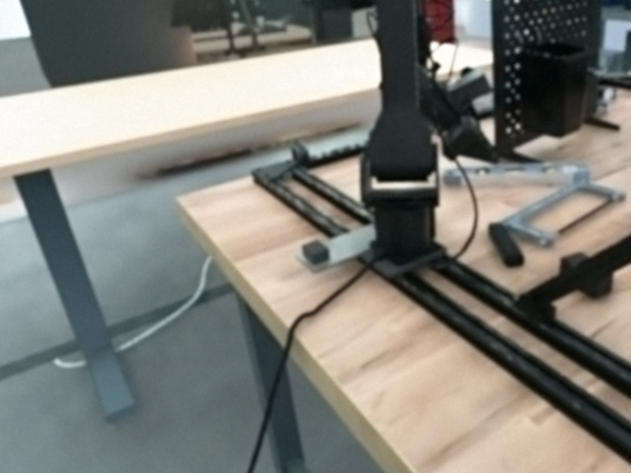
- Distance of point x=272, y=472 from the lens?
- ~1.343 m
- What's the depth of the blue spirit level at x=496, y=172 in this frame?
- ~0.816 m
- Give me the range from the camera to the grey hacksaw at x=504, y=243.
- ~0.620 m
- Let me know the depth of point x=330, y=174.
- ~0.936 m
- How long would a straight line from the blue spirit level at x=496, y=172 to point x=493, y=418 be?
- ~0.483 m
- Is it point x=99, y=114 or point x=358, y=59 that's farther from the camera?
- point x=358, y=59
